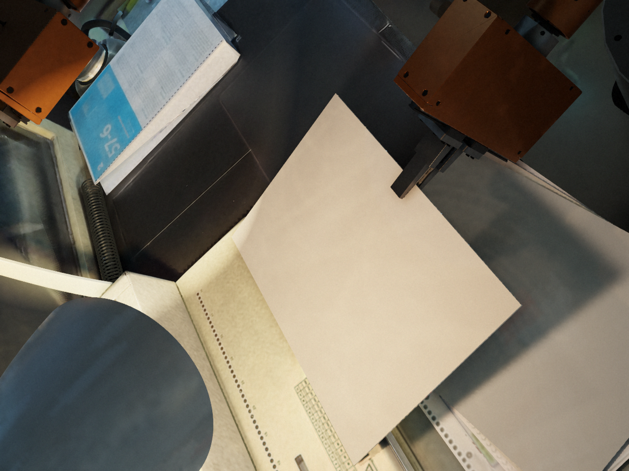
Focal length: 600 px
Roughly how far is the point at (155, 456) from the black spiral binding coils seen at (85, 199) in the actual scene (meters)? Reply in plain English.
It's about 0.724 meters.

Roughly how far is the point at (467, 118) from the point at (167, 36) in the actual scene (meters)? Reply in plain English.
It's about 0.625 meters.

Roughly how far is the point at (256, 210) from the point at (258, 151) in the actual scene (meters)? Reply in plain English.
It's about 0.137 meters.

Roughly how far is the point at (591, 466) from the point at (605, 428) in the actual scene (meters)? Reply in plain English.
It's about 0.031 meters.

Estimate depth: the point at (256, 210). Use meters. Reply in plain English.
Its depth is about 0.687 meters.

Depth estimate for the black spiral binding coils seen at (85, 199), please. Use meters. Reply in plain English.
Looks like 0.943 meters.

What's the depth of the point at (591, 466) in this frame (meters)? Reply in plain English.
About 0.461 meters from the camera.

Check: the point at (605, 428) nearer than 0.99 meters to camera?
yes

